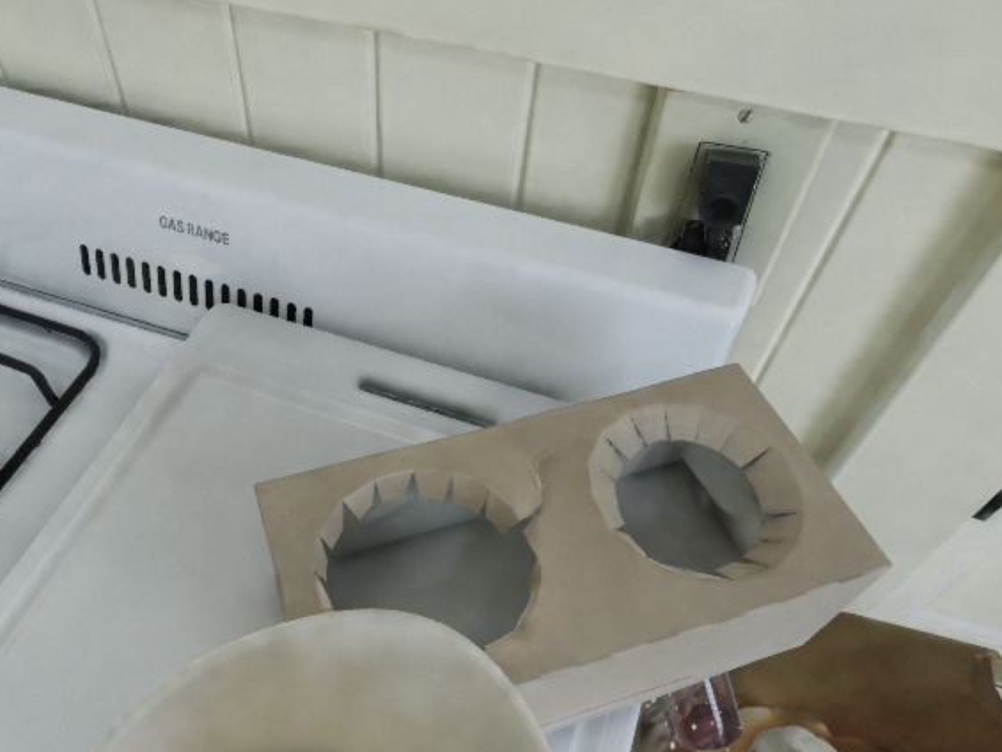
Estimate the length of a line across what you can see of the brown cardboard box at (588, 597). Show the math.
Real size ~ 12.2 cm
Edge pixels: (542, 413), (617, 709)
Size in pixels = sqrt((617 - 542)**2 + (709 - 413)**2) = 305 px
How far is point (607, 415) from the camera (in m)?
0.35
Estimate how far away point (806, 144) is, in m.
0.39
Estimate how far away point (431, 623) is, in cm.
16.5
